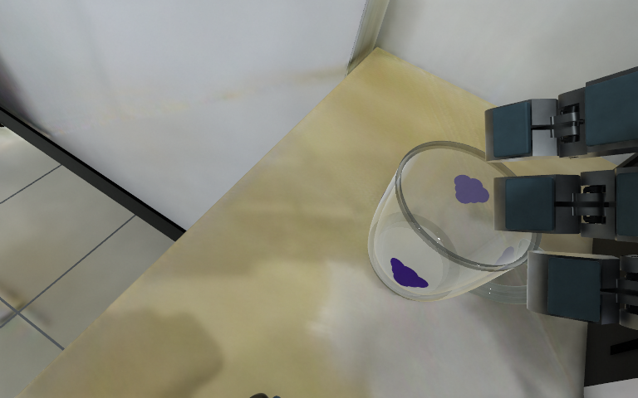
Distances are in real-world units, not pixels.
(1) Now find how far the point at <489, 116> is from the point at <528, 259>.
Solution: 0.066 metres
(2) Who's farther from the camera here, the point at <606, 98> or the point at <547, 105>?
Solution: the point at <547, 105>
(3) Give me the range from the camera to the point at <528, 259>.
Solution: 0.147 metres
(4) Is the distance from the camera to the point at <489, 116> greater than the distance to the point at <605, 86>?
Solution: yes
